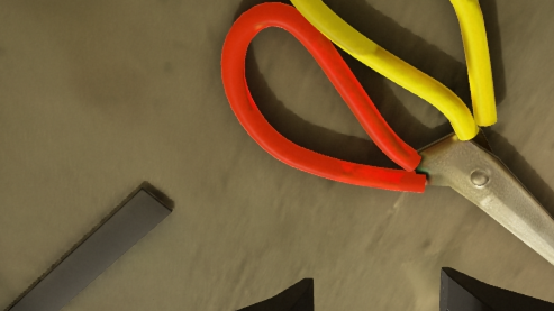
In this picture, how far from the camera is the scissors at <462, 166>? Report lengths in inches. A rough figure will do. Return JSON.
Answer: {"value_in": 11}
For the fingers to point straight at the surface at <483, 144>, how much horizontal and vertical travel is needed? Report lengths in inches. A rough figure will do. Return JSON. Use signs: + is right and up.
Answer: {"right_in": 2, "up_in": 1}
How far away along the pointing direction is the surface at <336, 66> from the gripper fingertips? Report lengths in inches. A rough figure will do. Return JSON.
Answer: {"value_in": 3}
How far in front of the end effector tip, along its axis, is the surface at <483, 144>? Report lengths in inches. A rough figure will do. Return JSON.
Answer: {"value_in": 3}
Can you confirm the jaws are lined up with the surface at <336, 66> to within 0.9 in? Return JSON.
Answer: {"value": false}
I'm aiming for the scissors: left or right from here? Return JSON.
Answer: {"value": "right"}
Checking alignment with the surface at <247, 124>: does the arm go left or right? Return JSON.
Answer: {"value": "left"}
